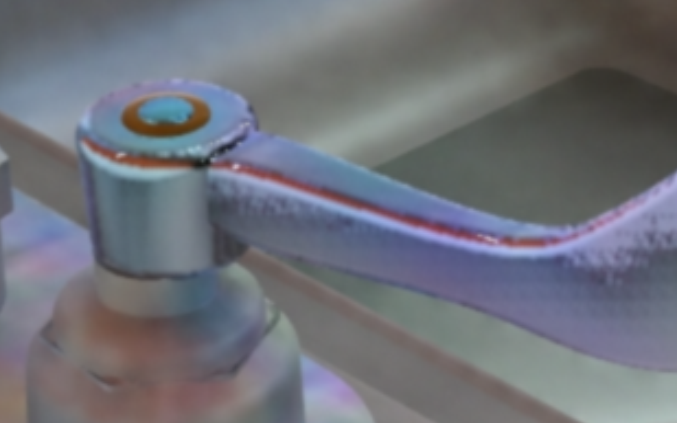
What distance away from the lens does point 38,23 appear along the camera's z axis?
66.1 centimetres

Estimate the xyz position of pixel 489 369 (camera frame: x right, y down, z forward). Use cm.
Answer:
(3.2, 3.3, 61.3)

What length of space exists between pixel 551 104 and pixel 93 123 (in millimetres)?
400

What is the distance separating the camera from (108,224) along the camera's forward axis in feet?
1.062

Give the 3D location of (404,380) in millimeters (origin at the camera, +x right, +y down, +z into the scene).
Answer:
(9, 23, 394)

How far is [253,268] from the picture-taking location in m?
0.421

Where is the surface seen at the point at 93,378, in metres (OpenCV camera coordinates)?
(-0.028, 0.019, 0.327)

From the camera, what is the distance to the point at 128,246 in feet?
1.062

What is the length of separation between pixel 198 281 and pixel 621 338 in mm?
53

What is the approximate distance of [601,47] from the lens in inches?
29.15

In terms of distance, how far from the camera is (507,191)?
677mm

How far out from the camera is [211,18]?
27.37 inches

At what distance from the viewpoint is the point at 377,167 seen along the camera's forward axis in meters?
0.688

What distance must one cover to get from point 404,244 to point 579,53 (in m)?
0.435

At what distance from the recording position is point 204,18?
0.694 metres
